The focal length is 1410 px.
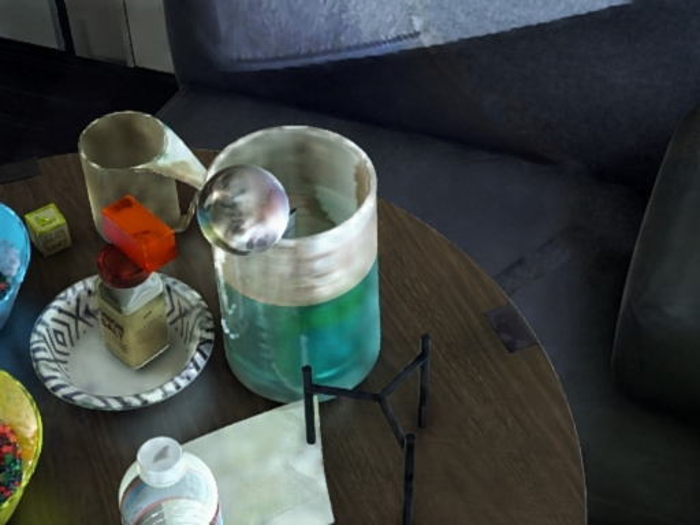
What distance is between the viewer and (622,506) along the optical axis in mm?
1888

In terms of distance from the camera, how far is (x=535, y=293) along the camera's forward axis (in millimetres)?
2112

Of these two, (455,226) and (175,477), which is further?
(455,226)

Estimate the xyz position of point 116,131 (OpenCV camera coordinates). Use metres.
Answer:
(-0.210, -0.118, 1.270)

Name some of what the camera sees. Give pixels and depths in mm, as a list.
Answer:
- orange block (129, 237): 1100 mm
- red capped spice jar (131, 334): 1146 mm
- ladle (242, 193): 937 mm
- wooden toy block (51, 237): 1266 mm
- yellow bowl (14, 404): 1098 mm
- black stand (424, 373): 1084 mm

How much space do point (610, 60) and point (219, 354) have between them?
1164mm

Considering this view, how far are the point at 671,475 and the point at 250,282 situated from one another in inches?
40.04

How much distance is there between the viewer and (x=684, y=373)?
1.889 metres

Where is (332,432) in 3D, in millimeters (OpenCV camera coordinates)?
(-14, 137, 1136)

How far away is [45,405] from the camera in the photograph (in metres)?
1.162

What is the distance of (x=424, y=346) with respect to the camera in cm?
106.0

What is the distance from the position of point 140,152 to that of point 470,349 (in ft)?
1.166

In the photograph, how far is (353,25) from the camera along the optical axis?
7.526 feet

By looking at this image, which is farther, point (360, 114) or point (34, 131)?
point (34, 131)

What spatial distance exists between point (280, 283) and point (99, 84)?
2130 millimetres

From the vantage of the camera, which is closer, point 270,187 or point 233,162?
point 270,187

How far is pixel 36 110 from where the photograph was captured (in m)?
3.021

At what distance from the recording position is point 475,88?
2.267 metres
